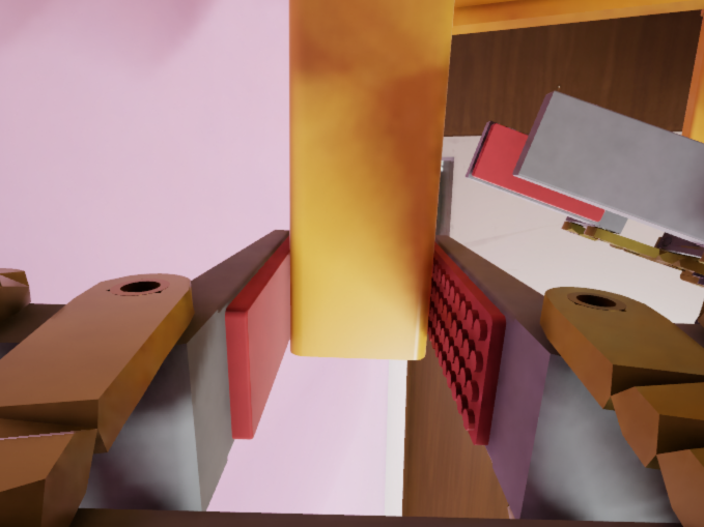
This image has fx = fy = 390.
nearest pick (pixel x=88, y=192, the yellow post seen at x=395, y=83):
the yellow post seen at x=395, y=83
nearest pick (pixel x=84, y=101, pixel x=402, y=417):
pixel x=84, y=101
nearest pick (pixel x=72, y=257, pixel x=443, y=6):
pixel x=443, y=6
nearest pick (pixel x=474, y=15, pixel x=438, y=146):
pixel x=438, y=146
point-to-point distance the yellow post seen at x=395, y=83–pixel x=474, y=15:
36.5 centimetres
